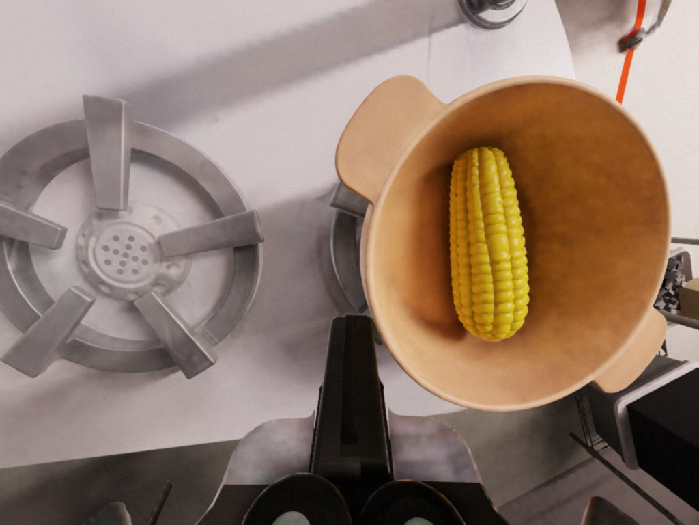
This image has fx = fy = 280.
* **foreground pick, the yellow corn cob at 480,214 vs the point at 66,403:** The yellow corn cob at 480,214
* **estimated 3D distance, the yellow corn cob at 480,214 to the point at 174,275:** 15.6 cm
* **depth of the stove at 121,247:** 14.1 cm
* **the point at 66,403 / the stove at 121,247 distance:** 10.3 cm
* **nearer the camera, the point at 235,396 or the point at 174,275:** The point at 174,275
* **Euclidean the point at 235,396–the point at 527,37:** 28.0 cm
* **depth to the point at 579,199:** 12.9 cm
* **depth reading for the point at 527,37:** 16.4 cm
